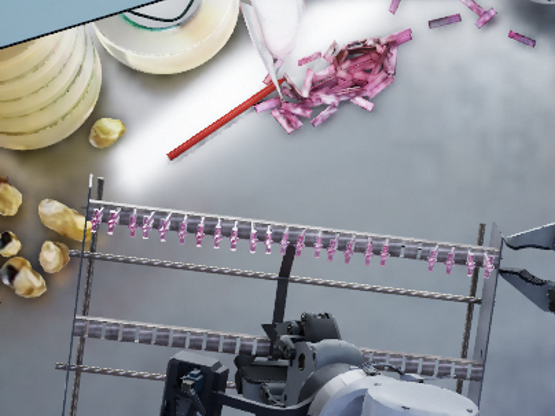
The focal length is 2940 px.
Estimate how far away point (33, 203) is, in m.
2.44
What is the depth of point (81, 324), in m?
2.12
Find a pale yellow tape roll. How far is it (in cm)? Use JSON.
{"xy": [206, 30], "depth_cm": 242.6}
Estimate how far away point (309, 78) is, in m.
2.45
